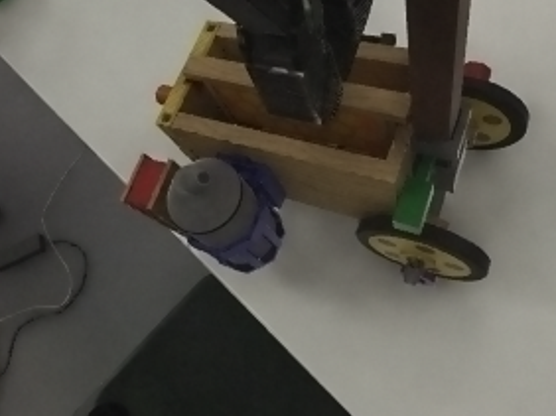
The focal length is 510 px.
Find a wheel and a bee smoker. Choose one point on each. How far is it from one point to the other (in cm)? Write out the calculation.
Wheel: at (438, 251), depth ~ 28.3 cm
Bee smoker: at (219, 196), depth ~ 26.2 cm
Difference in the image plane ~ 12.4 cm
Depth difference = 28.3 - 26.2 = 2.1 cm
Total distance = sqrt(difference in the image plane**2 + depth difference**2) = sqrt(12.4**2 + 2.1**2) = 12.6 cm
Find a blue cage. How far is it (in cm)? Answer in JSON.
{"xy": [263, 186], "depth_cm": 30.2}
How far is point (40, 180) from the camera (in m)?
1.525
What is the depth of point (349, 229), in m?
0.371
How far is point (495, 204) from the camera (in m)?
0.348
